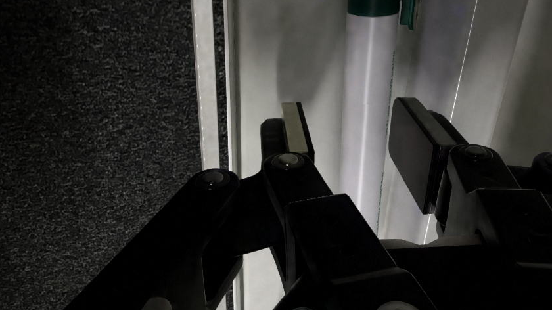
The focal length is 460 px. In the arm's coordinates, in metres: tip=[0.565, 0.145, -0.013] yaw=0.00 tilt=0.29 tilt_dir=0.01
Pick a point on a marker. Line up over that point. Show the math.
Marker: at (370, 96)
Going straight down, the gripper lands at: (320, 106)
Gap right in the picture ≈ 0.012 m
Gap up in the picture ≈ 0.008 m
Picture right, in the arm's axes = (cos(yaw), sin(yaw)) = (cos(0.00), sin(0.00)) = (1.000, 0.000)
Picture up, in the arm's axes = (-sin(yaw), cos(yaw)) = (0.000, 1.000)
Move = gap right * picture right + gap up * picture up = 0.012 * (1.000, 0.000) + 0.008 * (0.000, 1.000) = (0.012, 0.008) m
Goal = tip + move = (0.565, 0.145) + (0.012, 0.008) = (0.577, 0.153) m
Length of the move = sqrt(0.012^2 + 0.008^2) = 0.014 m
Lined up already (within 0.02 m)? 0.014 < 0.02, so yes
